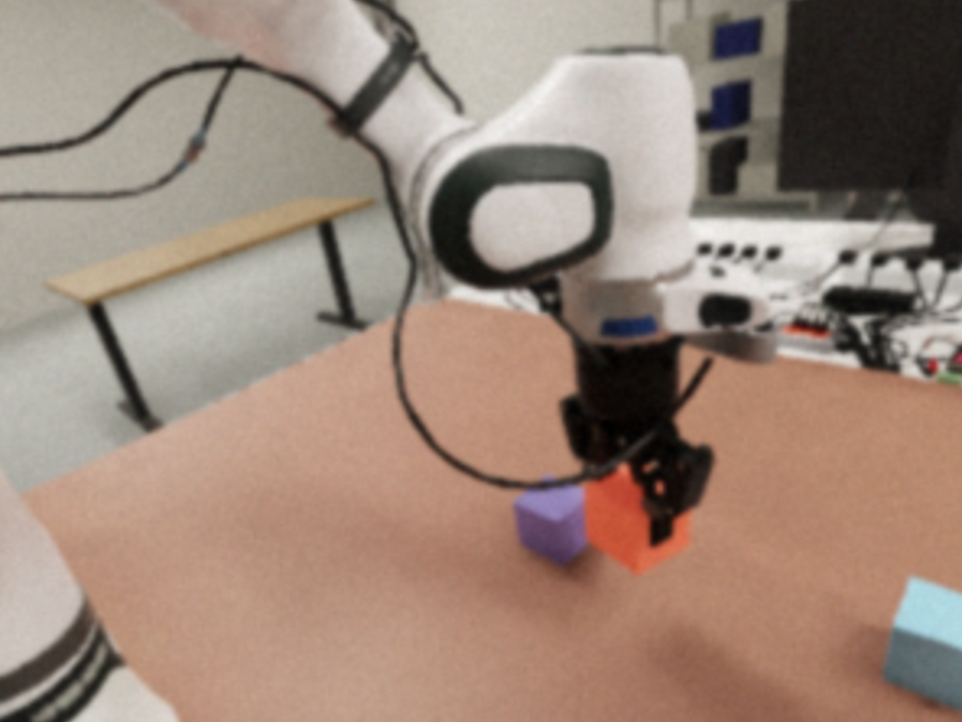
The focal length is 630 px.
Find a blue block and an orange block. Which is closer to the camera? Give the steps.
Blue block: at (953, 671), depth ≈ 44.9 cm
Orange block: at (612, 515), depth ≈ 51.6 cm
Depths: 44.9 < 51.6
Answer: blue block
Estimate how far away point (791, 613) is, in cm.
56.0
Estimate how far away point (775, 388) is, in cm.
88.2
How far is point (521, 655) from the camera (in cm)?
57.7
